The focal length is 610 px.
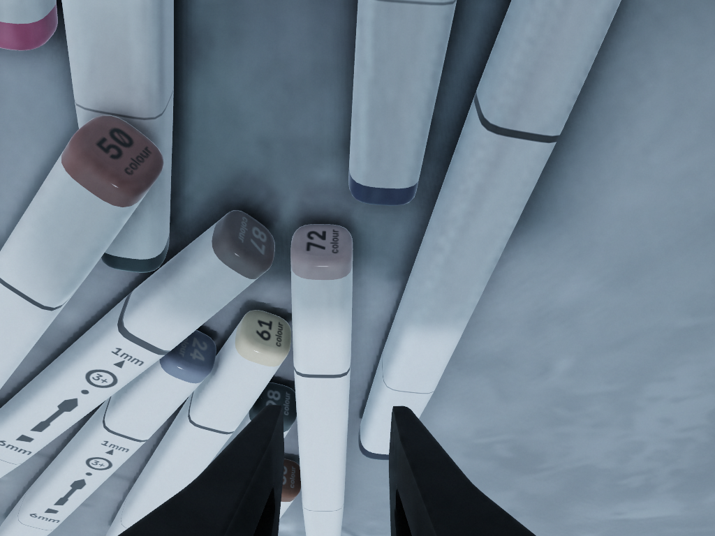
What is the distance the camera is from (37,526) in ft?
0.69

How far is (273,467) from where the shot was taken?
98mm

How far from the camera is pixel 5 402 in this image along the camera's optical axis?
18.2cm

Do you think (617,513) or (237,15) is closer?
(237,15)

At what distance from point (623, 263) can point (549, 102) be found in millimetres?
61

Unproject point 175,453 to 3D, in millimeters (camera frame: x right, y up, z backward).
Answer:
(-52, -53, -175)

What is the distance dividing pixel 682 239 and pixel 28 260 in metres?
0.13

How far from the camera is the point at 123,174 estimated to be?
91 mm

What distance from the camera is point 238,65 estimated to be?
10.7cm

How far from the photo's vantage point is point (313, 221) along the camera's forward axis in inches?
5.23

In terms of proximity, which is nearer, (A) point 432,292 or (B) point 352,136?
(B) point 352,136

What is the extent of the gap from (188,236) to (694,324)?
0.425ft

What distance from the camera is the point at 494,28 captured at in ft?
0.34

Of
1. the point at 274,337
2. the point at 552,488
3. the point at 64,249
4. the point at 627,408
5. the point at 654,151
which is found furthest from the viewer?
the point at 552,488

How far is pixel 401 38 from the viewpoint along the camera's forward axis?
3.51 inches

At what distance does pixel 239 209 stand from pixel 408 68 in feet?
0.17

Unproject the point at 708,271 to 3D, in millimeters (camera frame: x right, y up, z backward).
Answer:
(84, -1, -145)
